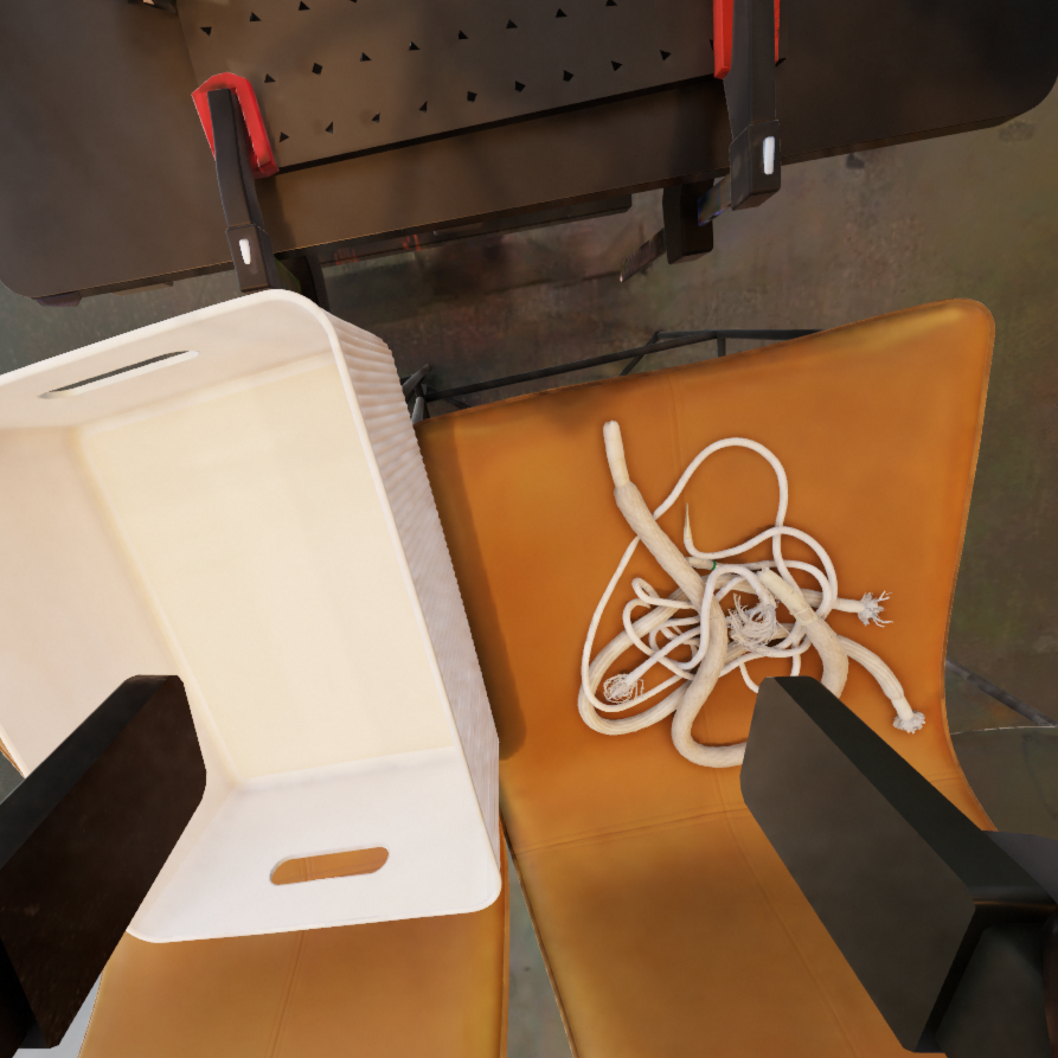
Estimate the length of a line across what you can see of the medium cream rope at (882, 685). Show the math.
Physical size ≈ 10.3 cm
Edge pixels: (848, 638), (915, 729)
Apparent size = sqrt((915 - 848)^2 + (729 - 638)^2) = 113 px
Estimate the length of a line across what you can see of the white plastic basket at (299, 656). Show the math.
Physical size ≈ 40.1 cm
Edge pixels: (100, 341), (271, 932)
Apparent size = sqrt((271 - 100)^2 + (932 - 341)^2) = 615 px
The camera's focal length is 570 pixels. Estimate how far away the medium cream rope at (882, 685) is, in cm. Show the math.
Depth = focal length * physical size / apparent size = 570 * 10.3 / 113 = 52.0 cm
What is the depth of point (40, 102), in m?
0.303
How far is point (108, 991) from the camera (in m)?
0.522
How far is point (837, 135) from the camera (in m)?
0.314
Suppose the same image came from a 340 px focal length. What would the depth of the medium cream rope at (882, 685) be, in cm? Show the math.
Depth = focal length * physical size / apparent size = 340 * 10.3 / 113 = 31.0 cm
